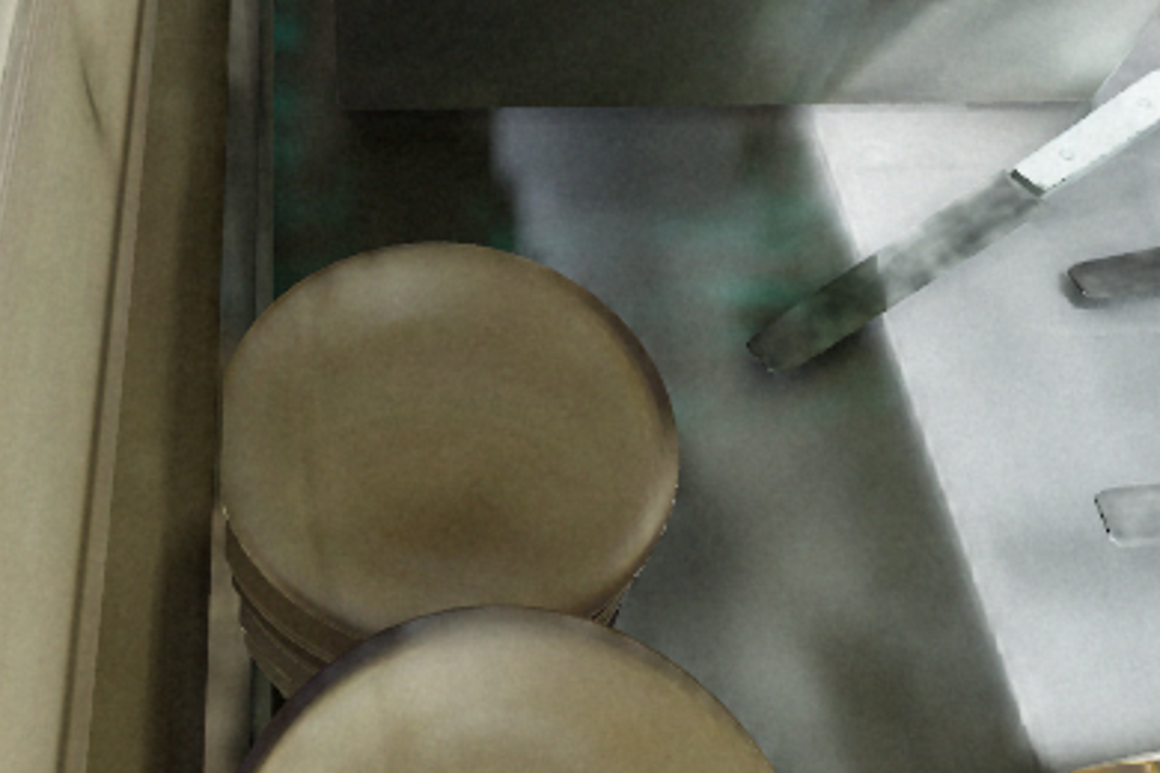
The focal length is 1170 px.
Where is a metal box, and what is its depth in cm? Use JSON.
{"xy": [742, 25], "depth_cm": 55.0}
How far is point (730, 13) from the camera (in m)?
0.543
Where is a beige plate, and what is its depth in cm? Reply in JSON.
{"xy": [468, 370], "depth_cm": 37.4}
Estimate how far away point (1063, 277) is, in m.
0.548
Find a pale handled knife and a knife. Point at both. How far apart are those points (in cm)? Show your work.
Pale handled knife: pixel (1081, 147), depth: about 57.5 cm
Knife: pixel (1099, 283), depth: about 53.3 cm
Offset across the image: about 7.0 cm
Depth offset = 57.5 - 53.3 = 4.2 cm
Straight-line distance = sqrt(offset across the image^2 + depth offset^2) = sqrt(7.0^2 + 4.2^2) = 8.2 cm
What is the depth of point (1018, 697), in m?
0.430
